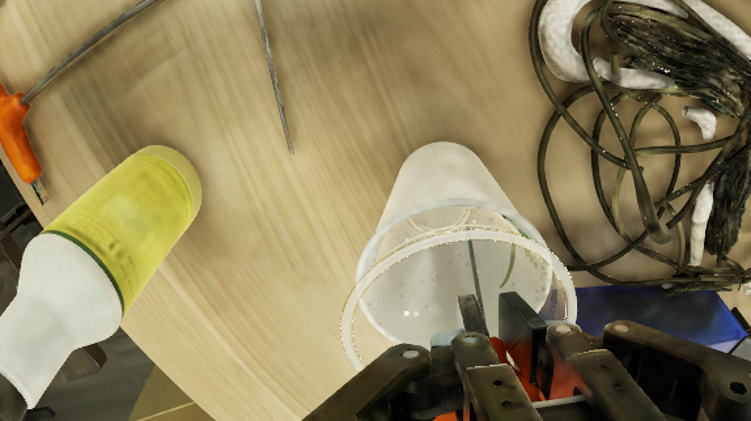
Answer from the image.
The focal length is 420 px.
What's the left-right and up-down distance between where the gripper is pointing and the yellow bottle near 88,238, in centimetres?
19.2 left, 3.2 up
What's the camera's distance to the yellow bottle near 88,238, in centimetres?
16.4
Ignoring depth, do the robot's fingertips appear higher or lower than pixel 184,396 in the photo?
higher
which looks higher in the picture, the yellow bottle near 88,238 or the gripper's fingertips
the yellow bottle near 88,238
